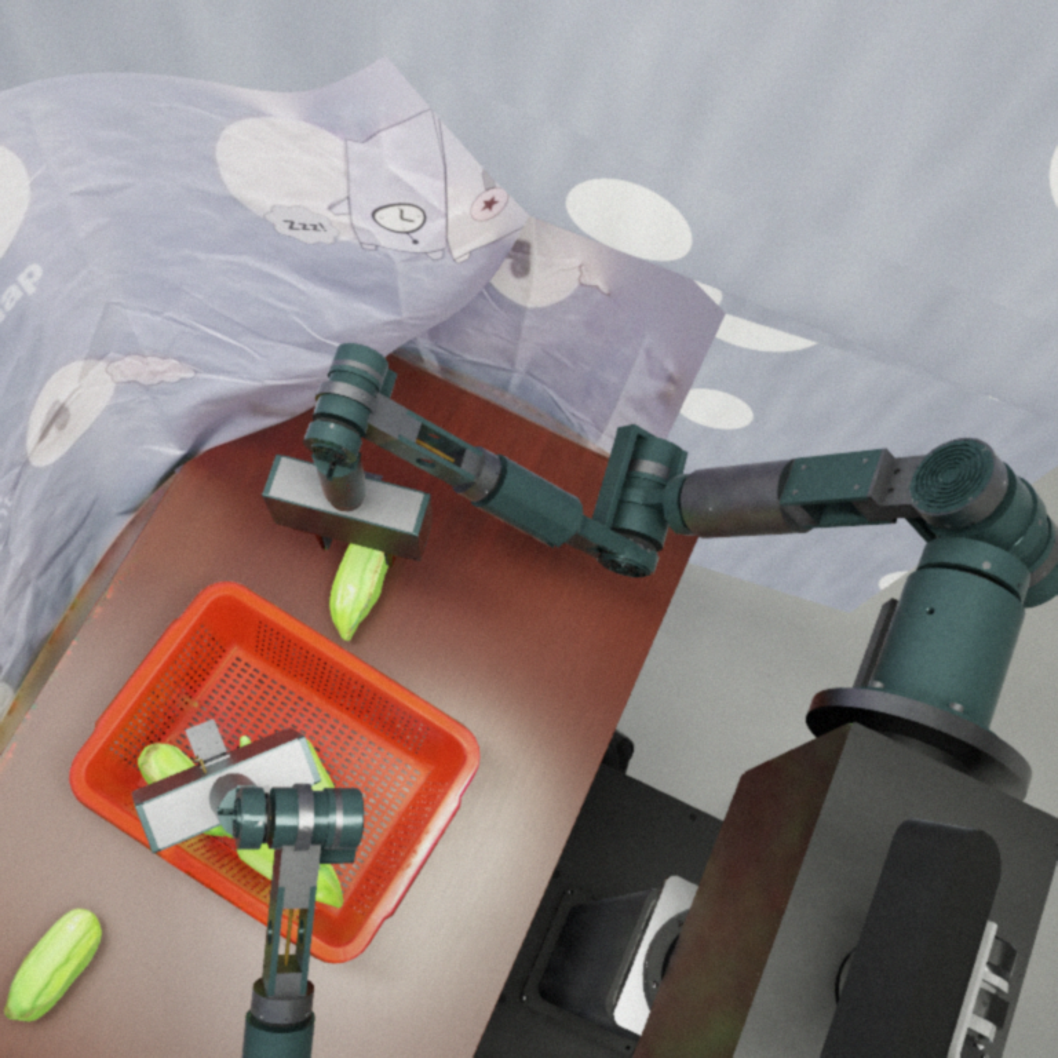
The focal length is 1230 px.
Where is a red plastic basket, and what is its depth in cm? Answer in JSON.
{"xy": [331, 930], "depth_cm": 123.9}
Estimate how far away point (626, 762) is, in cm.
201.1
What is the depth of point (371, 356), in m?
1.03
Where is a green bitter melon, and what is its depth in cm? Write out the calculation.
Position in the image: (72, 956)
Endpoints: (31, 950), (71, 982)
Size in the image = √((71 − 31)² + (982 − 950)²) = 51 px
Physical size ≈ 5.1 cm
Depth = focal length × physical size / size in the image = 1230 × 5.1 / 51 = 123.0 cm
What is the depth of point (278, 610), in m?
1.29
